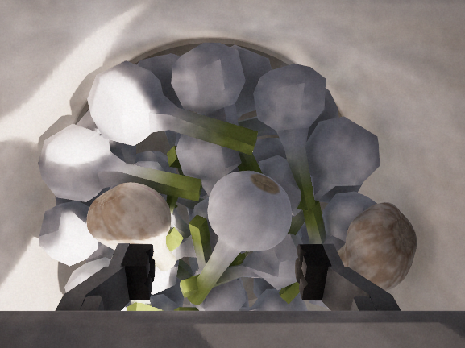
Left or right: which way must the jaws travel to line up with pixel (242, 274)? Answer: right
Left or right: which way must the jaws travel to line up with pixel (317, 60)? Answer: right
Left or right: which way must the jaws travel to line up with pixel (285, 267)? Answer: right
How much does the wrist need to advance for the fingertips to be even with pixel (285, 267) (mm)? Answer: ~58 mm
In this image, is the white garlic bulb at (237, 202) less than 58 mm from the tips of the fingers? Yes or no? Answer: yes
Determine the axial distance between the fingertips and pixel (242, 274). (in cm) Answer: ~6.1 cm
